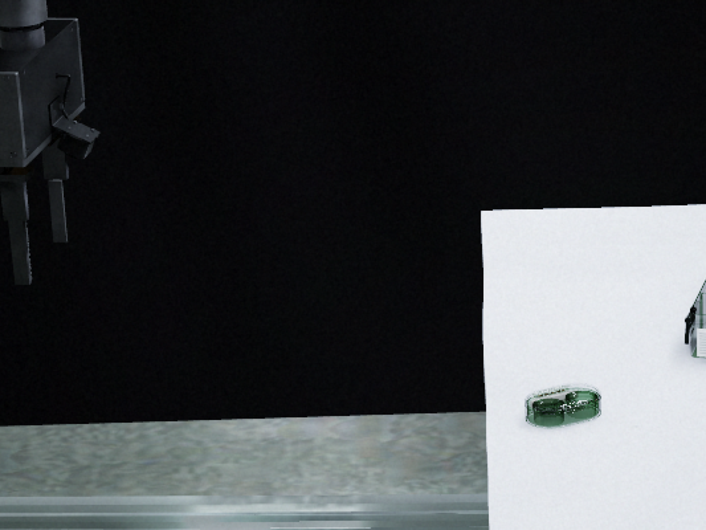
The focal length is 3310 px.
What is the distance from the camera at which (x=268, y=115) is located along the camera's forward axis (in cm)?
383.2

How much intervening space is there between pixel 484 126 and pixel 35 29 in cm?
126.0

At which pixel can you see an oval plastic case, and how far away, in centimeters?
(566, 407), 256.0 centimeters

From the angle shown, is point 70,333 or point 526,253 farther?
point 70,333

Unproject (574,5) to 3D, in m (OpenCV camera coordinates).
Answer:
(0.255, -0.298, 3.807)

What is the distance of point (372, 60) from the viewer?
3807 millimetres

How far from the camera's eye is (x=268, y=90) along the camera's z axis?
150.58 inches

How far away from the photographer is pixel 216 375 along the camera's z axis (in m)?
3.93

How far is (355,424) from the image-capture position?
13.842 feet

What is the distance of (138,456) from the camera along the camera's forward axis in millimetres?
4150

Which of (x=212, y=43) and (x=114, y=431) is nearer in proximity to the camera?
(x=212, y=43)

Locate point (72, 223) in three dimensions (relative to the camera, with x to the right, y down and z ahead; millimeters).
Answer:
(-329, -49, 3873)

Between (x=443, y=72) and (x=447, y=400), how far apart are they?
407 mm

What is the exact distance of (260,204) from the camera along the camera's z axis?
12.664 ft

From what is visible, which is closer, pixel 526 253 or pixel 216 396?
pixel 526 253

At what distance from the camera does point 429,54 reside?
3797 mm

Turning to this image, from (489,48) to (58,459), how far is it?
2.625ft

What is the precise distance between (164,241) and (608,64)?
56.0cm
